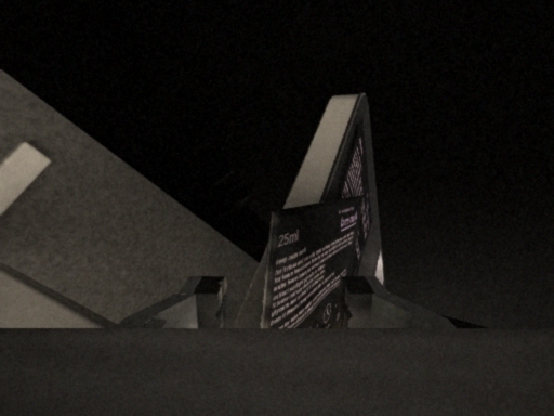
range to the spot at (179,272) ... 1191 millimeters.
est. distance the spot at (140,83) to the spot at (335,315) ... 871 millimeters.
Euclidean distance the spot at (81,57) to the spot at (176,347) ... 888 millimeters.
front-most of the spot at (335,315), the spot at (193,313) ... The spot at (193,313).
the spot at (81,57) distance from lens ... 703 millimeters.
the spot at (140,83) camera depth ... 820 millimeters.
